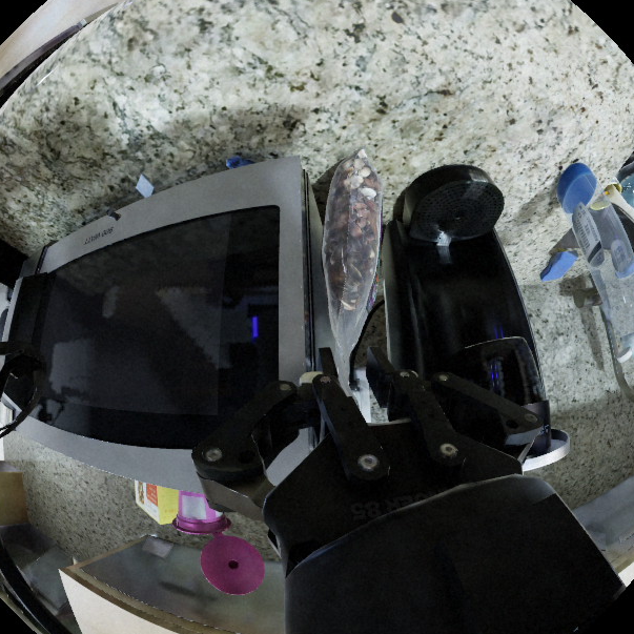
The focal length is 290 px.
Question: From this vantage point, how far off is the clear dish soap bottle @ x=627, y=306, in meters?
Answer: The depth is 0.173 meters.

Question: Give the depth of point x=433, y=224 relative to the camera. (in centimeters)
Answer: Point x=433, y=224 sits about 31.6 centimeters away.

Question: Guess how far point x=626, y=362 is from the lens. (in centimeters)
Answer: 45.5 centimeters or so.

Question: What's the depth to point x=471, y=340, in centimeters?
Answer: The depth is 31.0 centimeters.

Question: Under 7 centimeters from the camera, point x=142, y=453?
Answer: No

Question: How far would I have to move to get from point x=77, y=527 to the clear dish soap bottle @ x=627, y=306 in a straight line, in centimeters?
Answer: Straight line: 132.6 centimeters.

